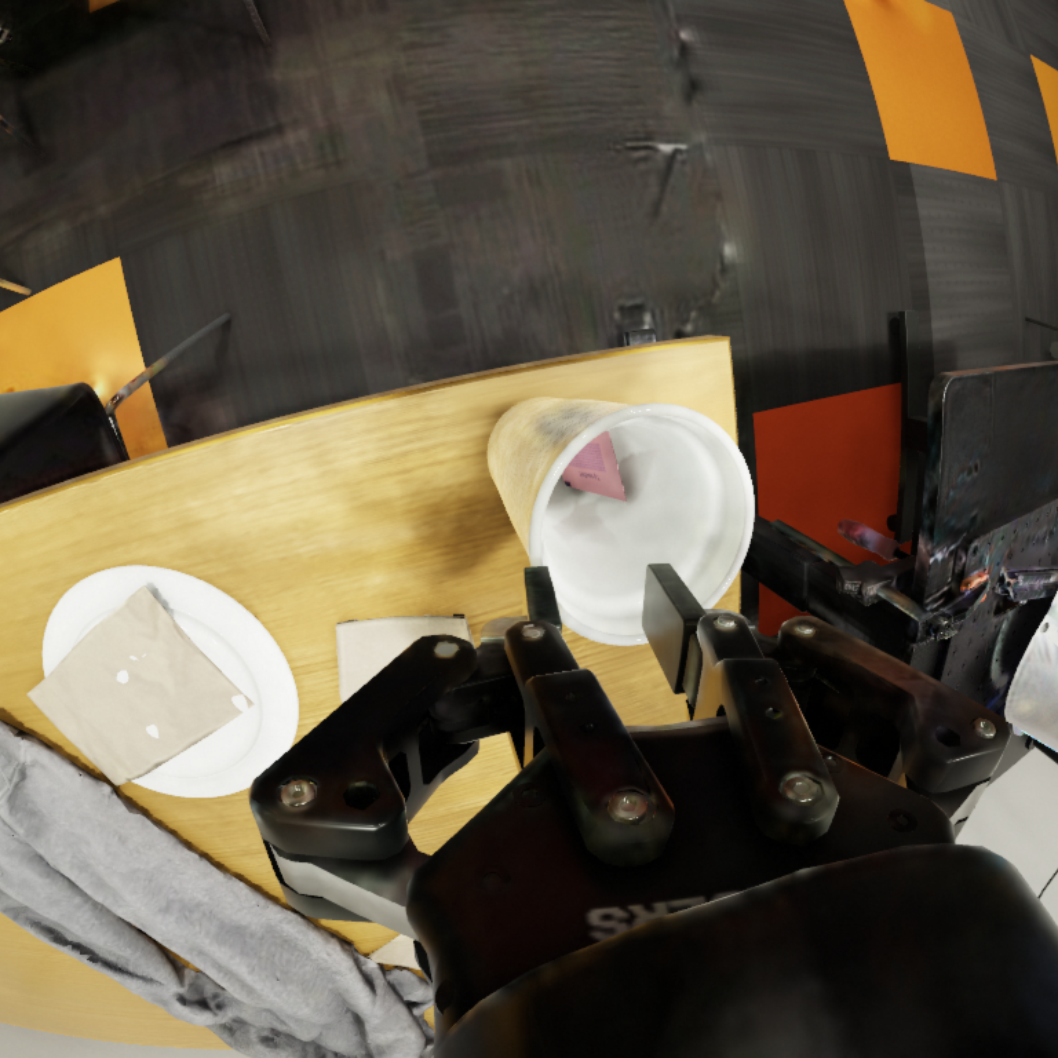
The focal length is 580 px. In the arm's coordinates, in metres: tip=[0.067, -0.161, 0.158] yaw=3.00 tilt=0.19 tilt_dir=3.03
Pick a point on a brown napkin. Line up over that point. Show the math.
Brown napkin: at (113, 721)
Where the gripper would land: (533, 519)
Offset right in the picture ≈ -0.265 m
Offset up in the picture ≈ -0.150 m
Picture right, in the arm's axes = (cos(yaw), sin(yaw)) = (cos(3.00), sin(3.00)) = (-0.990, 0.141)
Picture up, in the arm's axes = (-sin(yaw), cos(yaw)) = (-0.141, -0.990)
Move = offset right × picture right + offset up × picture up = -0.265 × (-0.990, 0.141) + (-0.150) × (-0.141, -0.990) = (0.284, 0.111) m
Goal = tip + move = (0.067, -0.161) + (0.284, 0.111) = (0.351, -0.050) m
Length of the move = √(0.284² + 0.111²) = 0.305 m
Lined up before the move (within 0.02 m)? 0.305 ≥ 0.02, so no
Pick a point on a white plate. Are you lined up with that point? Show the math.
White plate: at (263, 725)
Where the gripper would land: (533, 519)
Offset right in the picture ≈ -0.157 m
Offset up in the picture ≈ -0.163 m
Picture right, in the arm's axes = (cos(yaw), sin(yaw)) = (cos(3.00), sin(3.00)) = (-0.990, 0.141)
Picture up, in the arm's axes = (-sin(yaw), cos(yaw)) = (-0.141, -0.990)
Move = offset right × picture right + offset up × picture up = -0.157 × (-0.990, 0.141) + (-0.163) × (-0.141, -0.990) = (0.178, 0.139) m
Goal = tip + move = (0.067, -0.161) + (0.178, 0.139) = (0.245, -0.022) m
Length of the move = √(0.178² + 0.139²) = 0.226 m
Lined up (within 0.02 m)? 0.226 ≥ 0.02, so no
